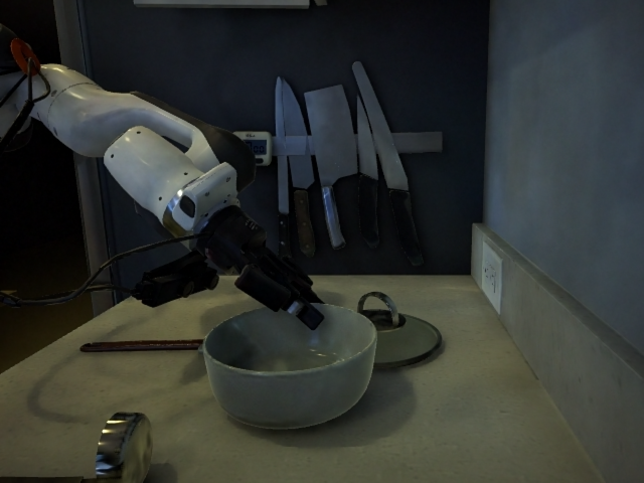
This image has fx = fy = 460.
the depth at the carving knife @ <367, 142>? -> About 85.1 cm.
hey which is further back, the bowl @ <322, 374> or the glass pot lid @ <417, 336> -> The glass pot lid.
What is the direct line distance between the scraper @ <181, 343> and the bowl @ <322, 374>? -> About 27.9 cm.
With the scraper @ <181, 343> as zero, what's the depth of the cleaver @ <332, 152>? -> About 25.8 cm.
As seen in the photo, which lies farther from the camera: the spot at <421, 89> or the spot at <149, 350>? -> The spot at <421, 89>.
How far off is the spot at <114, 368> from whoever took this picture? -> About 56.0 cm.
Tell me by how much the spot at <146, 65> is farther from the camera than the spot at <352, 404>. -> About 46.7 cm.
